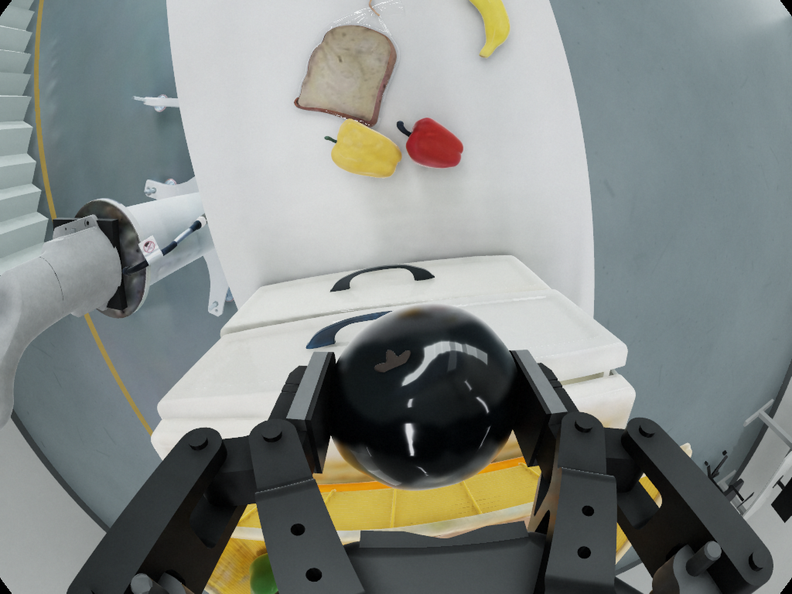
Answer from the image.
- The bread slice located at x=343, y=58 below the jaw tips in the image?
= no
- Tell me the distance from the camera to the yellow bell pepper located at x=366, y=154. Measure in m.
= 0.383
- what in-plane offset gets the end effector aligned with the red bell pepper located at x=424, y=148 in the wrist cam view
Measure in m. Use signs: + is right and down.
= (0.025, -0.097)
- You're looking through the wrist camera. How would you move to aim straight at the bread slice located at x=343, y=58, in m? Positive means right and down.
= (-0.081, -0.233)
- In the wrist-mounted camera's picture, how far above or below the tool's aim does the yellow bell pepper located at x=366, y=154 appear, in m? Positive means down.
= -0.090
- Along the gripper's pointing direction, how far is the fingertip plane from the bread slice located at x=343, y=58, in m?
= 0.368
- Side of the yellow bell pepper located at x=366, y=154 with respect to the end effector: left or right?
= left
